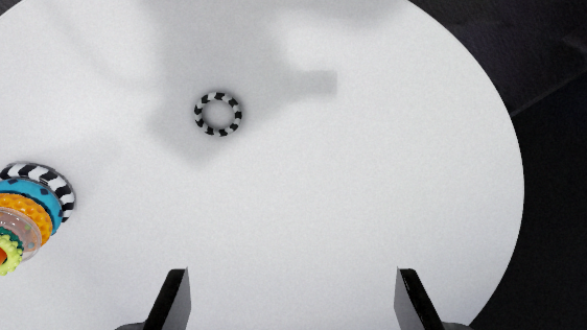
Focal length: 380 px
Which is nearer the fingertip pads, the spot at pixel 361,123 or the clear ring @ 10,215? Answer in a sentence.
Out of the spot at pixel 361,123 and the clear ring @ 10,215, the TCP is closer to the spot at pixel 361,123.
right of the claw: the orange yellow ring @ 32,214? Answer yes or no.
no
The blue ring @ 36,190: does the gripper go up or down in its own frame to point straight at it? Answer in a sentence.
In the end effector's frame, pointing straight at the blue ring @ 36,190 requires the gripper to move down.
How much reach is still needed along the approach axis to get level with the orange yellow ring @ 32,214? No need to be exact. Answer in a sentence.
To be level with the orange yellow ring @ 32,214, the gripper must still advance 26 centimetres.
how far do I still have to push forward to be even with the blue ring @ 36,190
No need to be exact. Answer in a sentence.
The forward offset of the blue ring @ 36,190 from the gripper's fingertips along the tool axis is 29 centimetres.
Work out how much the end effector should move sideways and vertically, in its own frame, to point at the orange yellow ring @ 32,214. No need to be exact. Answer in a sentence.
To line the gripper up with the orange yellow ring @ 32,214 in its own frame, it should move 31 centimetres left and 12 centimetres down.
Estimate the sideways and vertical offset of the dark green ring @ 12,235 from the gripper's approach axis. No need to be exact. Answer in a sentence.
The in-plane displacement from the gripper axis to the dark green ring @ 12,235 amounts to 31 centimetres left and 13 centimetres down.
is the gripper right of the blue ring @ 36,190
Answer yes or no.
yes
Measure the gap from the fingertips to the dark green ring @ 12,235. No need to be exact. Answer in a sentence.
From the end effector fingertips to the dark green ring @ 12,235 it is 41 centimetres.
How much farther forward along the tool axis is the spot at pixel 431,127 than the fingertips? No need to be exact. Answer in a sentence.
The approach depth from the fingertips to the spot at pixel 431,127 is about 35 centimetres.
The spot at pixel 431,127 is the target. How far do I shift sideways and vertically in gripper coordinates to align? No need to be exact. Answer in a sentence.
The in-plane displacement from the gripper axis to the spot at pixel 431,127 amounts to 20 centimetres right and 4 centimetres down.
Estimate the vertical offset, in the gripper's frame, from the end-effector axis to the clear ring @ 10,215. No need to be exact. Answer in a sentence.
For the arm to point straight at the clear ring @ 10,215, its up/down shift in the gripper's frame is 11 centimetres down.
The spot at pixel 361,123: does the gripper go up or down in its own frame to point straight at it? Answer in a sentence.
To aim directly at the spot at pixel 361,123, the end effector must shift, in its own frame, down.
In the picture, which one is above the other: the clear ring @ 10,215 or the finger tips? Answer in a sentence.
The clear ring @ 10,215 appears above the finger tips in the picture.
